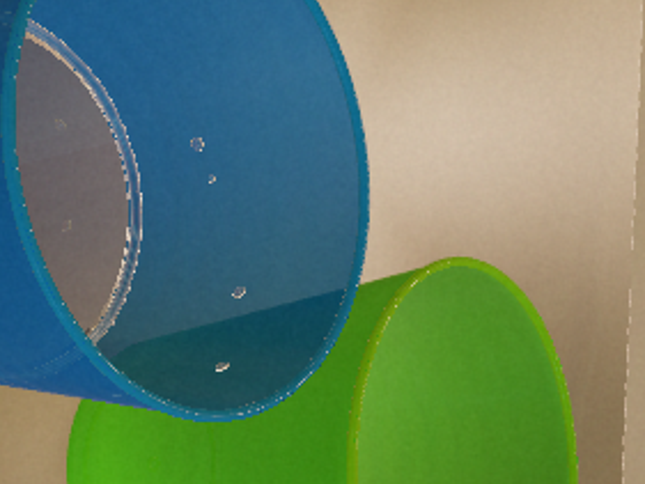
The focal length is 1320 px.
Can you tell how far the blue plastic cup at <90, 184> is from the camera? Around 9.1 inches.
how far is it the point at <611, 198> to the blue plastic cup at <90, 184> Around 11.3 inches.
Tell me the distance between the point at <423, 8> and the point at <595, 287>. Around 5.0 inches.
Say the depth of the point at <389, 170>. Around 14.5 inches.
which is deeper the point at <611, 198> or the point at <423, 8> The point at <611, 198>.
